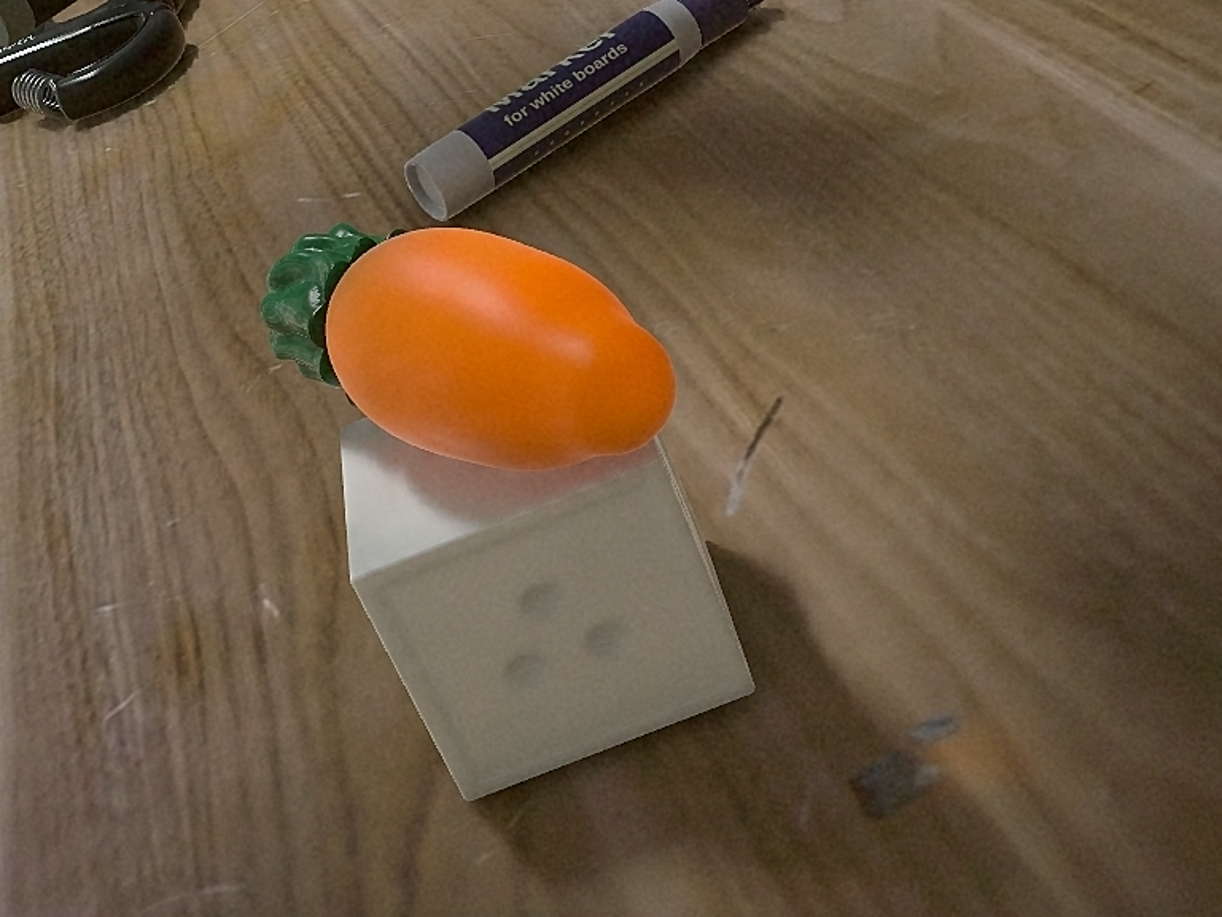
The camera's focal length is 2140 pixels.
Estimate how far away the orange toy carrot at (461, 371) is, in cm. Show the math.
True size ≈ 3.6 cm
Opposite edges: (441, 454), (496, 235)
Size in pixels = √((496 - 441)² + (454 - 235)²) = 226 px
Distance from the camera = focal length × true size / size in pixels = 2140 × 3.6 / 226 = 34.1 cm
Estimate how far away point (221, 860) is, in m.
0.382
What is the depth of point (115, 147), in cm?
72.3
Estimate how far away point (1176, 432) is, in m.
0.387
